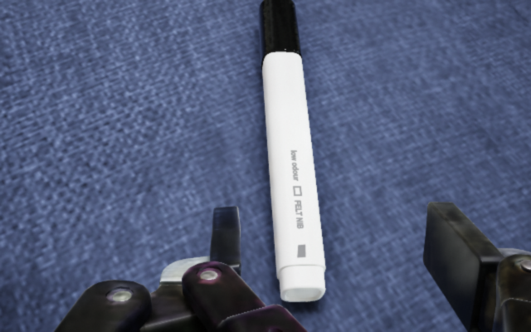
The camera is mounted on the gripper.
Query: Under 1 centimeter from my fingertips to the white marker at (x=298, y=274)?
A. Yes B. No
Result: B. No
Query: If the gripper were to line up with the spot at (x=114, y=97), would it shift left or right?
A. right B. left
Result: B. left
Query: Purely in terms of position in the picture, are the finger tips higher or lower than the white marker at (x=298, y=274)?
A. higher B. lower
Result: A. higher
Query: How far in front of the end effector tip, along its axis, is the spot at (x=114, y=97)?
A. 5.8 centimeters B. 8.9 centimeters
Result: B. 8.9 centimeters
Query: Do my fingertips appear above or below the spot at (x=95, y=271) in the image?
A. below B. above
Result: B. above
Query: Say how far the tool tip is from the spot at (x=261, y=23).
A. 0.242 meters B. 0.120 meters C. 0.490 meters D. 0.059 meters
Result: B. 0.120 meters
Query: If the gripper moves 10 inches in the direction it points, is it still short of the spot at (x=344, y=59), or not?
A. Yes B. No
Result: B. No
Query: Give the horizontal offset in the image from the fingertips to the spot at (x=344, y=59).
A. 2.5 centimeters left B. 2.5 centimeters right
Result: B. 2.5 centimeters right
